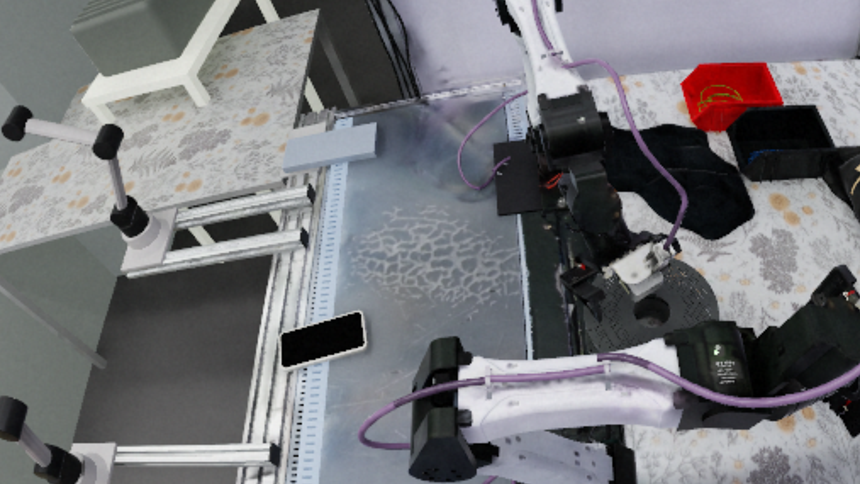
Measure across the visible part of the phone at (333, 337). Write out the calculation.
Real size ~ 15.6 cm
Edge pixels: (280, 352), (366, 329)
Apparent size = sqrt((366 - 280)**2 + (352 - 329)**2) = 89 px
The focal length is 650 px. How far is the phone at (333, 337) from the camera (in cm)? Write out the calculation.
Distance = focal length * real size / apparent size = 650 * 15.6 / 89 = 113.9 cm
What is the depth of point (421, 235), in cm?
115.4
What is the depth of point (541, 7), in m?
0.72
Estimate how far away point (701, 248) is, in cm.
96.7
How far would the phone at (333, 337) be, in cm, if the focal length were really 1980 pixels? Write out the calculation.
Distance = focal length * real size / apparent size = 1980 * 15.6 / 89 = 347.1 cm
